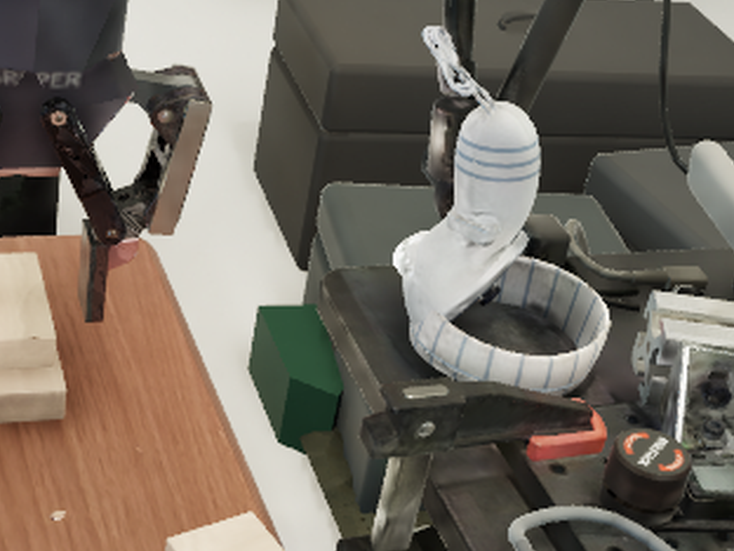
the spot at pixel (518, 472)/the spot at pixel (262, 399) farther from lens: The spot at pixel (262, 399).
farther from viewpoint the spot at pixel (318, 253) vs the spot at pixel (161, 85): The spot at pixel (318, 253).
the spot at pixel (492, 182) depth value: 66 cm.
depth of the spot at pixel (532, 502): 61 cm.
